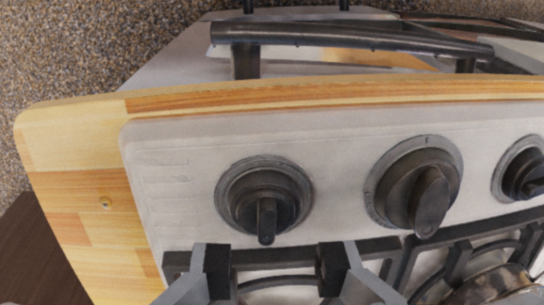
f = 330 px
Input: From this photo, how wide is the stove knob at (278, 196), in cm? A rough figure will do.
Output: 3 cm
Input: Which is at a greater distance from the camera, the oven door at (261, 15) or the stove knob at (278, 196)?
Output: the oven door
